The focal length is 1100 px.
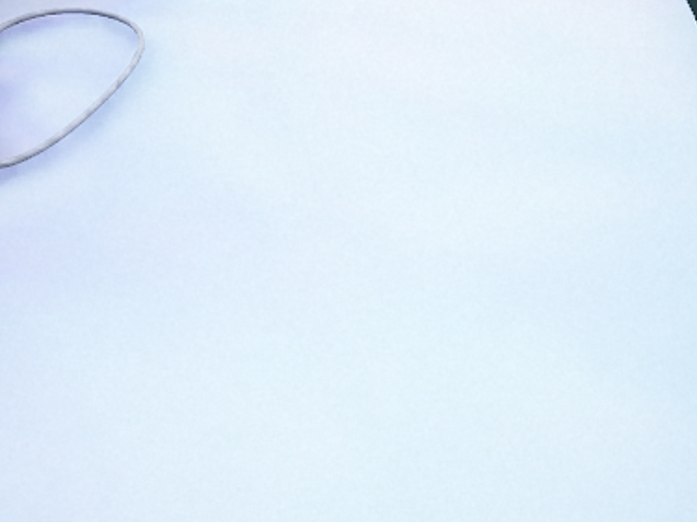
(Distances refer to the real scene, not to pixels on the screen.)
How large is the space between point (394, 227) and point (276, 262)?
2.7 centimetres

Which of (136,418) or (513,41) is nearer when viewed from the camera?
(136,418)

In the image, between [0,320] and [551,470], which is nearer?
[551,470]

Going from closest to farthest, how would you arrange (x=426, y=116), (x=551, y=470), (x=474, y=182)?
(x=551, y=470)
(x=474, y=182)
(x=426, y=116)

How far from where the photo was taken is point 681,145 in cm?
25.8

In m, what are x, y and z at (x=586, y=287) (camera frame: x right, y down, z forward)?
(0.045, 0.005, 0.207)

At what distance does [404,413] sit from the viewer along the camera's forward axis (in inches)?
6.90

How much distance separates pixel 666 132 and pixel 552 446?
12.0cm

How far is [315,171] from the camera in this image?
0.799 feet

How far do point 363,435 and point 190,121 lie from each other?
0.118m

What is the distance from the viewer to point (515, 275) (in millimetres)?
210

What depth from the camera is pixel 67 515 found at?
0.155 meters

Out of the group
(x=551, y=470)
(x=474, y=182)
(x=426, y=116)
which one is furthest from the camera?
(x=426, y=116)

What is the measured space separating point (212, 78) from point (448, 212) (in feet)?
0.288

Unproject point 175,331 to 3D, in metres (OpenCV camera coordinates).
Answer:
(-0.030, 0.012, 0.193)

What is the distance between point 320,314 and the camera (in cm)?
19.8

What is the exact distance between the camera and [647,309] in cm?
20.1

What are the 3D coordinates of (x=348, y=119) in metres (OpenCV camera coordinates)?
(0.000, -0.034, 0.266)

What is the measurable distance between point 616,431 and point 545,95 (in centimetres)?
12.8

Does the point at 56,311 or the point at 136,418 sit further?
the point at 56,311

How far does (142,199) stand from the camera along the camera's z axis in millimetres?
232

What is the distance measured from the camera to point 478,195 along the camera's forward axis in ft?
0.773

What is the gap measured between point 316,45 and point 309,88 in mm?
29
